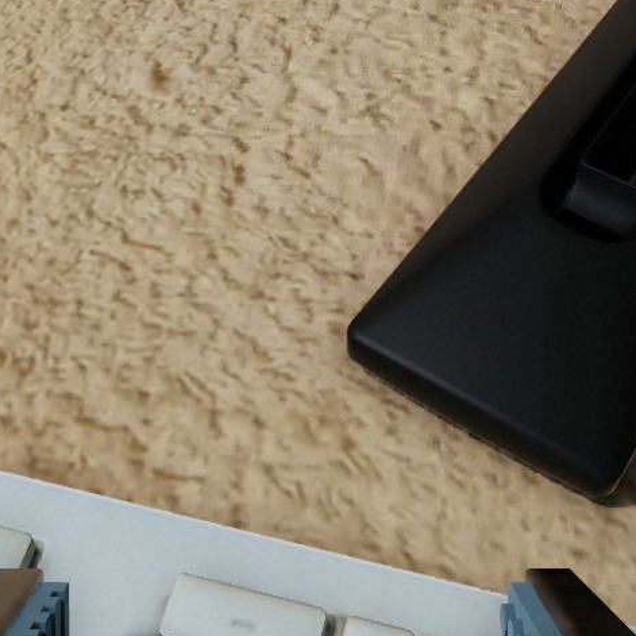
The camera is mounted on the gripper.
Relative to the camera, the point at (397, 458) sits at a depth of 167 millimeters.
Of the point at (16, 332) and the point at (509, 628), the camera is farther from the point at (16, 332).
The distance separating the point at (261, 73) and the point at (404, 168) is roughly 36 millimeters.
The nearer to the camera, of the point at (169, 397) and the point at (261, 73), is the point at (169, 397).
